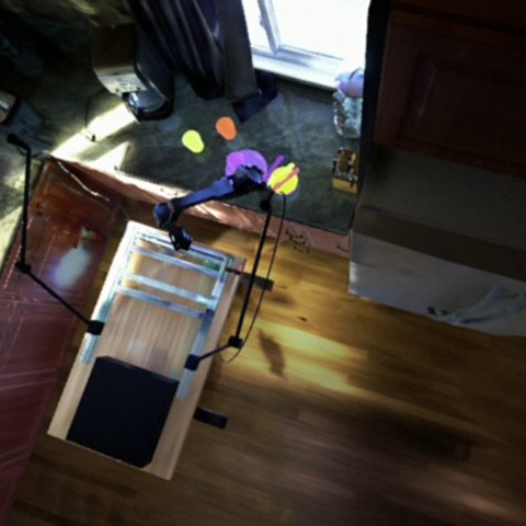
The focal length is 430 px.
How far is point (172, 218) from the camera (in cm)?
158.4
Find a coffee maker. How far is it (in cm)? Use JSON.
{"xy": [111, 48], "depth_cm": 167.6}
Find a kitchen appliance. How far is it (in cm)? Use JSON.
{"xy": [150, 98], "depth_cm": 188.5}
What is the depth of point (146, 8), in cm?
167.6
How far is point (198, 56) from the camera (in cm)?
182.8
